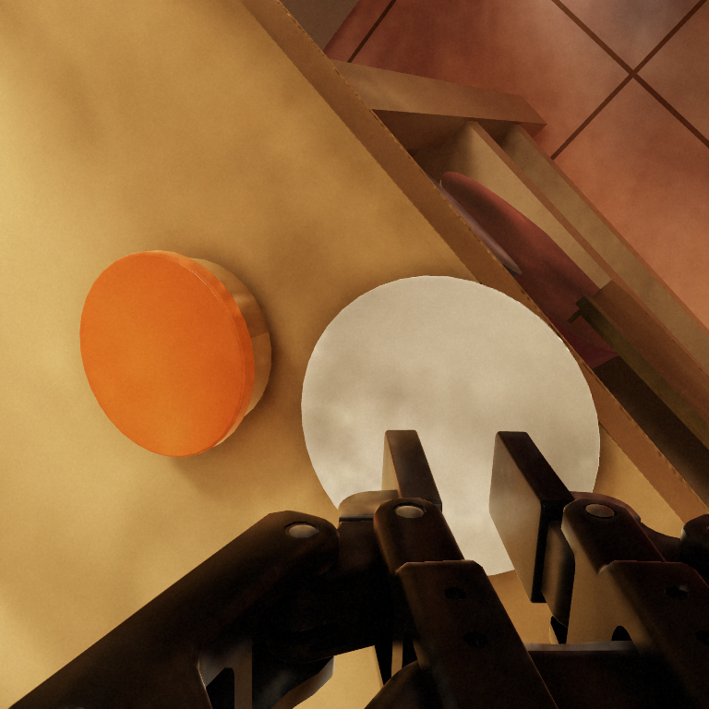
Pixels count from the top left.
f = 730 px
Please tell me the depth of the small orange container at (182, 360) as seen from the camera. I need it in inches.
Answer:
approximately 10.5 inches
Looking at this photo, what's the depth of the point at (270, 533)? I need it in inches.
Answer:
approximately 4.5 inches
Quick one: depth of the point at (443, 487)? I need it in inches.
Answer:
approximately 10.0 inches
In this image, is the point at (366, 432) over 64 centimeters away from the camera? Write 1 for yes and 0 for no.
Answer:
0
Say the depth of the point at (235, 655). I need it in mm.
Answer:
approximately 96 millimeters
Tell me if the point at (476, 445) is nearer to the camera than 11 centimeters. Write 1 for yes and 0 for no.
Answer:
0
